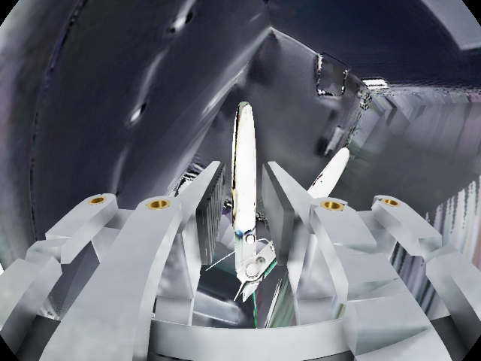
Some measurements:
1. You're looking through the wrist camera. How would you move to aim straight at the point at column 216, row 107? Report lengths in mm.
17 millimetres left, 42 millimetres up
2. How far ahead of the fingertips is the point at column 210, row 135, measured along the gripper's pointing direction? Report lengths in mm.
22 millimetres
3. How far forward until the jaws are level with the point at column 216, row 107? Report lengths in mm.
12 millimetres
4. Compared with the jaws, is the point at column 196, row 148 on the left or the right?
left
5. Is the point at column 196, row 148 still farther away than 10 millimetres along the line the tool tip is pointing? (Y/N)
Y
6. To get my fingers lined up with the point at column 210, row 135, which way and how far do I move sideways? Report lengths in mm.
23 millimetres left
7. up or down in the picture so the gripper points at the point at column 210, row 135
up
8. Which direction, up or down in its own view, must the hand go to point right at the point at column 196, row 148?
up
